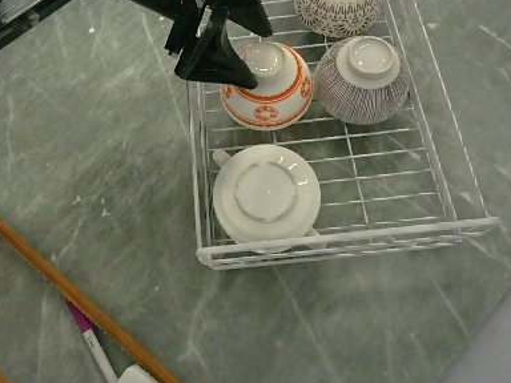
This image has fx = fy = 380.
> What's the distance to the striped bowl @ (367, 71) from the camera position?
roughly 16.2 inches
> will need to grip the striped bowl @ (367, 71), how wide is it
roughly 4.3 inches
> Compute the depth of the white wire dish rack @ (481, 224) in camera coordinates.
roughly 12.1 inches
